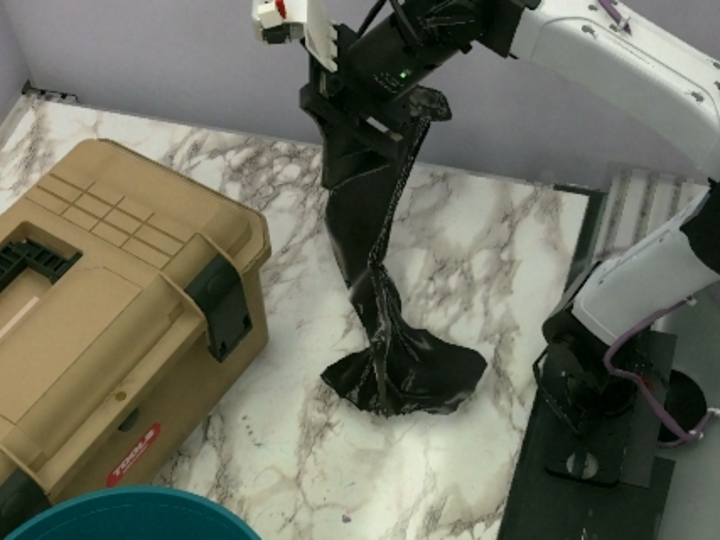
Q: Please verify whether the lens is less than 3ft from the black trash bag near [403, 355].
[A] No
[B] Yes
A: [A]
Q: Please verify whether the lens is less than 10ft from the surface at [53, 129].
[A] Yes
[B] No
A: [A]
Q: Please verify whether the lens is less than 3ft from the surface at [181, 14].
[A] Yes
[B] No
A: [B]
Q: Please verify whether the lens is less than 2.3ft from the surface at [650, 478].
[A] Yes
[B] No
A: [B]
